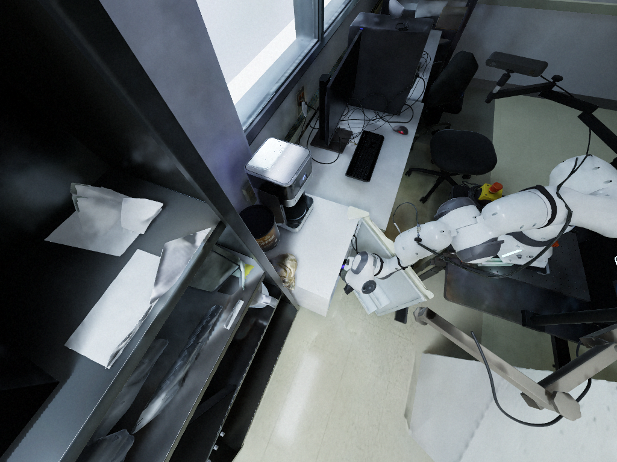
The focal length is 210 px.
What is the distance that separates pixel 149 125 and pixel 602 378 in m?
2.635

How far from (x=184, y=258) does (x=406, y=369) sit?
1690mm

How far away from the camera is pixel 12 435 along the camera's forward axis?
0.787 ft

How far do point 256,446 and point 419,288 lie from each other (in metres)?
1.422

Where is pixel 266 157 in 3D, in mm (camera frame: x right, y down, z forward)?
(-159, -274, 781)

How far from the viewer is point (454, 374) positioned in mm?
1085

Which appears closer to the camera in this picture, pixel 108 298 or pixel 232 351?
pixel 108 298

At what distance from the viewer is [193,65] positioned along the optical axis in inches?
21.44

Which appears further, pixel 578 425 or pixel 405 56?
pixel 405 56

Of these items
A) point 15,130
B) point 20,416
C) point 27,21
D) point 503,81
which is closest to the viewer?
point 27,21

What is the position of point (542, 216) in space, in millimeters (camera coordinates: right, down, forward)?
(612, -39, 546)

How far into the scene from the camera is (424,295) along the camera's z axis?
887mm

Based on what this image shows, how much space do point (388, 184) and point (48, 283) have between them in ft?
4.571

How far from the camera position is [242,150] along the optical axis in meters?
0.848

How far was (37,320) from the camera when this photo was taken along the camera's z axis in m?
0.313

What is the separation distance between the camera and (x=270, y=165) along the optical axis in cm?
76.3

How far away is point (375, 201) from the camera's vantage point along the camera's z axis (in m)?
1.261
